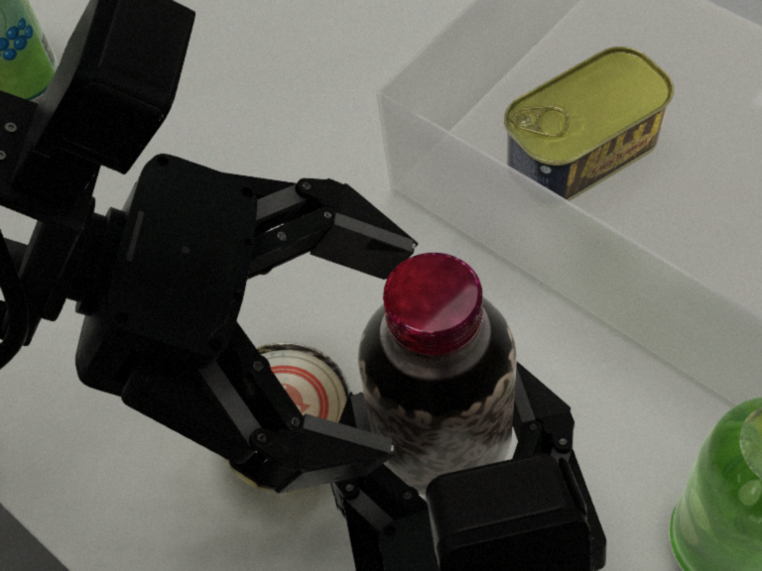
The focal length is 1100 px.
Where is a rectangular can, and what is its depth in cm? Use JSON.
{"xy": [583, 103], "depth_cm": 65.9}
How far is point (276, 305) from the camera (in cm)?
66.1
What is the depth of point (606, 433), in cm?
60.2
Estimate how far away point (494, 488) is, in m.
0.33
